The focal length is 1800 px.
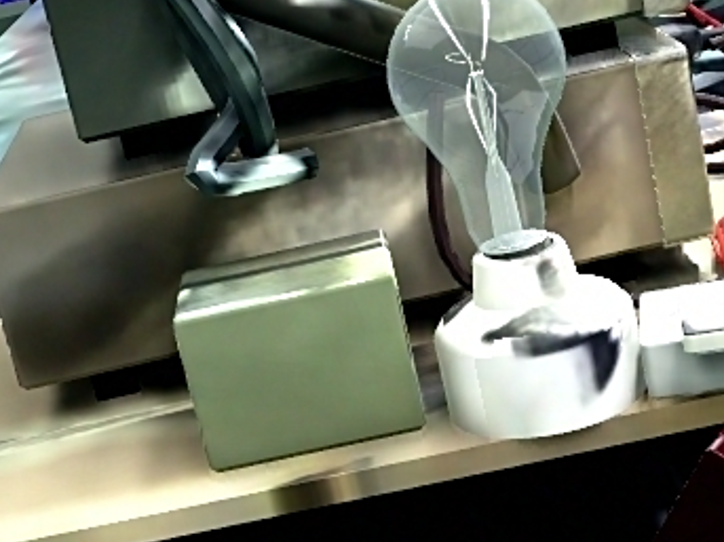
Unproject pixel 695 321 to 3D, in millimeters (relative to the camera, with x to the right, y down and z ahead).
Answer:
(129, 20, 705)

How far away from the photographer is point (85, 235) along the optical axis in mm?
816

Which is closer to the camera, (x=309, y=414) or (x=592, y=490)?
(x=309, y=414)

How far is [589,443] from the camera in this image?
2.362 ft

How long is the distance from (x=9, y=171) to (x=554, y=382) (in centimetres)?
32.0

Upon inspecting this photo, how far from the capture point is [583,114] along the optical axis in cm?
81.7

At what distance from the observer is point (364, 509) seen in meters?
0.89

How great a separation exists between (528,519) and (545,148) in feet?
0.58

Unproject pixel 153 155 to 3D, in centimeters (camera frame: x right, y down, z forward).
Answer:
(-9.9, -5.5, 84.6)

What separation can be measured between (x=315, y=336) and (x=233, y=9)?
0.15m

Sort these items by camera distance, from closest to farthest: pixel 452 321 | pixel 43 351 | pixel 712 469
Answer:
pixel 712 469, pixel 452 321, pixel 43 351

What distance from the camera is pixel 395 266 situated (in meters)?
0.83

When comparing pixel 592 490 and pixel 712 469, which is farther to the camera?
pixel 592 490

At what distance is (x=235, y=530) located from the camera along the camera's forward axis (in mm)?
897

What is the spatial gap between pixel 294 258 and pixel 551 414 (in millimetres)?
137

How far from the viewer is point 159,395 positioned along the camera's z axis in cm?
85.8

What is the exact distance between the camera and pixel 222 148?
738mm
